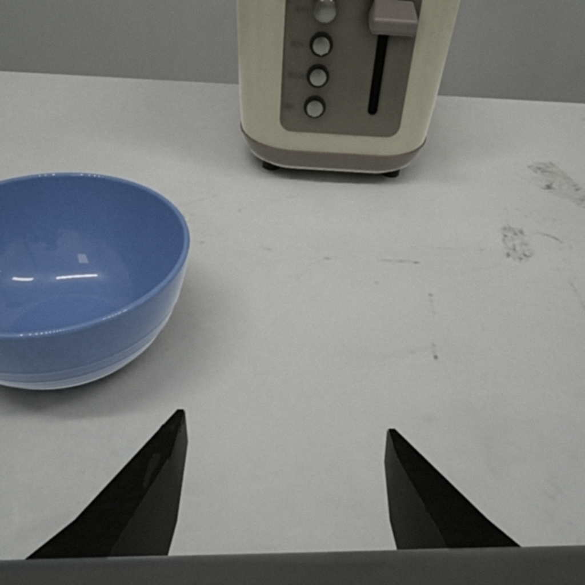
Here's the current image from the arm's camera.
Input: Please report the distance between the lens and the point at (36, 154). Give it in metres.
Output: 0.490 metres
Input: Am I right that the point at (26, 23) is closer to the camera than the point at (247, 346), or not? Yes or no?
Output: no
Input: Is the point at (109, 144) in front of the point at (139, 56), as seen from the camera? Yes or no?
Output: yes
